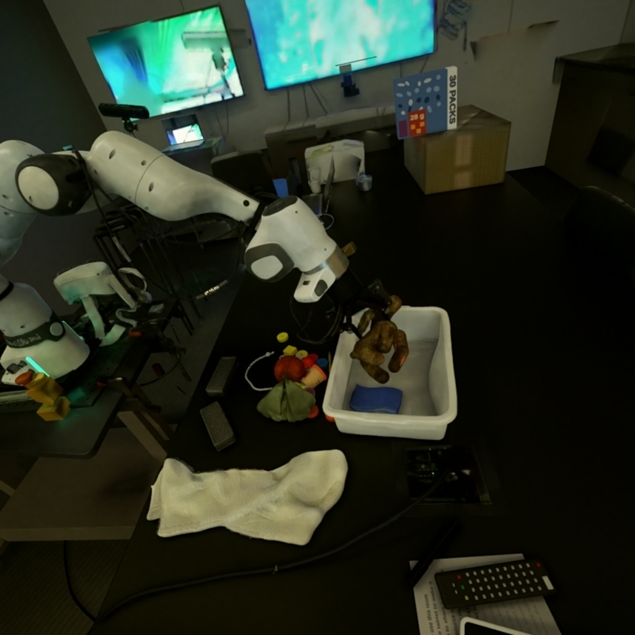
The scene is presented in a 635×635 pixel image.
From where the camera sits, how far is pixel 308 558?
1.992ft

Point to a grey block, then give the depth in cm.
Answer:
[221, 437], 82.6 cm

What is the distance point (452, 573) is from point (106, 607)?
1.943ft

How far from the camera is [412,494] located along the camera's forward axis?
26.60 inches

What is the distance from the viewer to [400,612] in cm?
54.5

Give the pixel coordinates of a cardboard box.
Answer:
(434,167)

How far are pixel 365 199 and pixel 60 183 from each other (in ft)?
4.899

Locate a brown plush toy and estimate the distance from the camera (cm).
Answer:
[384,337], 72.8 cm

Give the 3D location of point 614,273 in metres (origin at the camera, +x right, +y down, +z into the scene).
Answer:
(0.883, -0.130, 1.060)

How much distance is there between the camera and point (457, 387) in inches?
33.28

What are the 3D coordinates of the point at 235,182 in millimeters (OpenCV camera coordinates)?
(-552, -910, 2393)

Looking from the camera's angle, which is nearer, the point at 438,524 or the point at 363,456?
the point at 438,524

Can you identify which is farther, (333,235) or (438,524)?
(333,235)

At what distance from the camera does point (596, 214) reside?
1.165 m

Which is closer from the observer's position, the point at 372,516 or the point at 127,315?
the point at 372,516

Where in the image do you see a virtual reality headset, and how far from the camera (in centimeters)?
(72,285), 99.8 centimeters

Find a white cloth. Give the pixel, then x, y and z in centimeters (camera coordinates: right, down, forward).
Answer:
[255,509], at (-11.8, 36.8, 68.4)

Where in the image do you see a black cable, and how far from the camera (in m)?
[402,511], 0.602 m

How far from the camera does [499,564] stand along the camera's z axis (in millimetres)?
552

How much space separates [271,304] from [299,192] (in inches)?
44.74

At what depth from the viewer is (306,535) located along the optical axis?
0.632 metres

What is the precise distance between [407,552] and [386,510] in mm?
74

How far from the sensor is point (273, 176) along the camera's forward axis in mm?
2358
